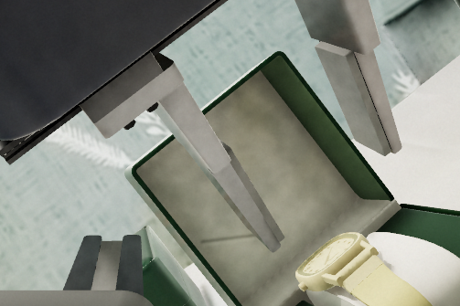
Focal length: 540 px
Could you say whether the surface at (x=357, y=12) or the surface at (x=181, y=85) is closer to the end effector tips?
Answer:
The surface at (x=181, y=85) sits closer.
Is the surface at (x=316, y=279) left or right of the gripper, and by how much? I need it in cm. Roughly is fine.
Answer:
I'd say 8 centimetres right.
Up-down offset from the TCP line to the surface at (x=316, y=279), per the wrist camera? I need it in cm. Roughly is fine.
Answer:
6 centimetres down.
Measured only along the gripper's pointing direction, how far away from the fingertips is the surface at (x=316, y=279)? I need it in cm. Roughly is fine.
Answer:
9 centimetres.
